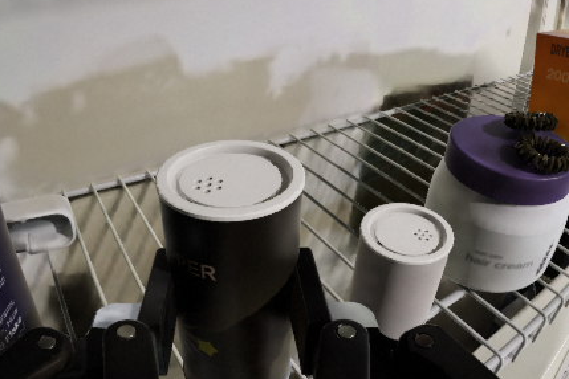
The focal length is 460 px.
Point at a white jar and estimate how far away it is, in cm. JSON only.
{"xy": [505, 251], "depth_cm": 23.4}
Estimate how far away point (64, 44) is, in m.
0.36
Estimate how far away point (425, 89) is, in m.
0.60
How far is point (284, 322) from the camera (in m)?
0.14
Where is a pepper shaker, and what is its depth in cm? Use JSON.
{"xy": [226, 228], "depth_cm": 11.2}
